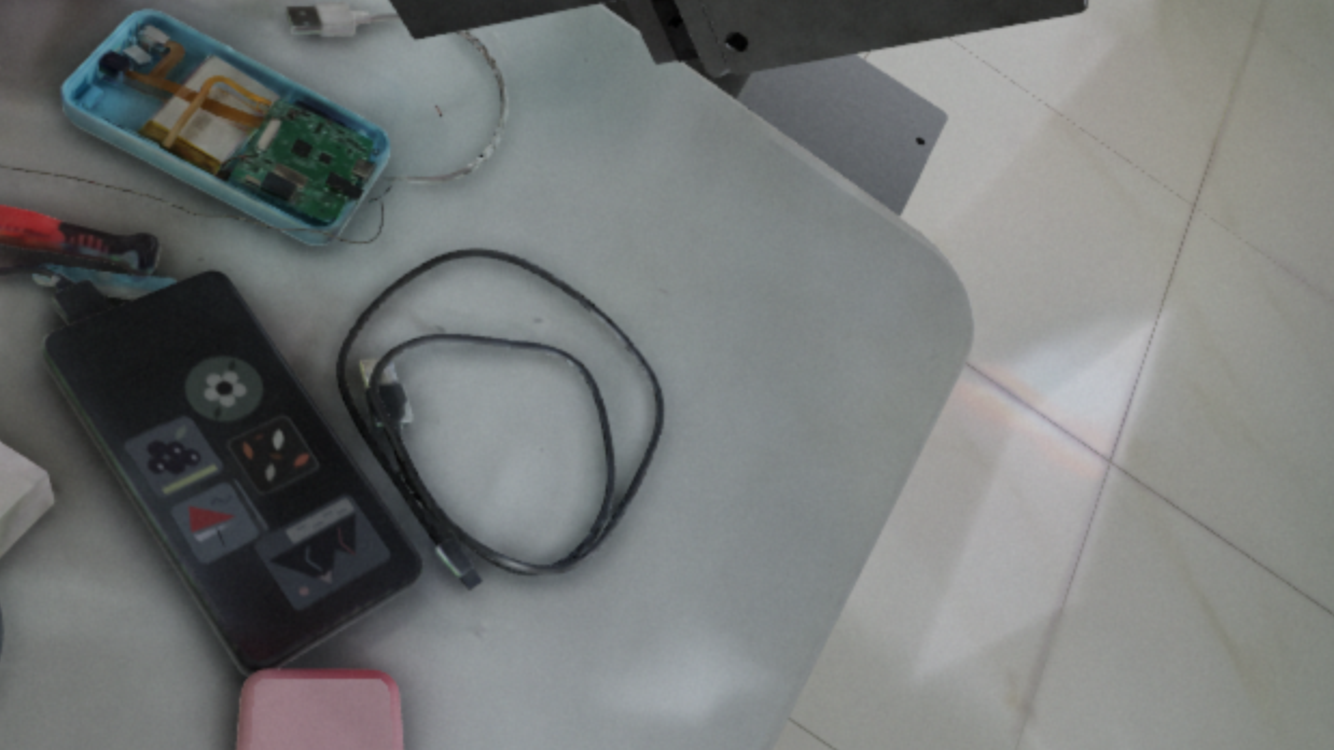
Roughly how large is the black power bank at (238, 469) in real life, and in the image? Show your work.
Actual span ≈ 14.3 cm
Edge pixels: (131, 301), (341, 631)
Apparent span = √((341 − 131)² + (631 − 301)²) = 391 px
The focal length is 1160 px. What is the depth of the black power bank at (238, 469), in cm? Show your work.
Distance = focal length × actual span ÷ apparent span = 1160 × 14.3 ÷ 391 = 42.4 cm
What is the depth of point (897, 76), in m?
1.820
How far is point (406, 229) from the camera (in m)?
0.488
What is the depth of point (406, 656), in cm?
40.5
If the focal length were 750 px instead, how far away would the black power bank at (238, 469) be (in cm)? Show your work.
Distance = focal length × actual span ÷ apparent span = 750 × 14.3 ÷ 391 = 27.4 cm
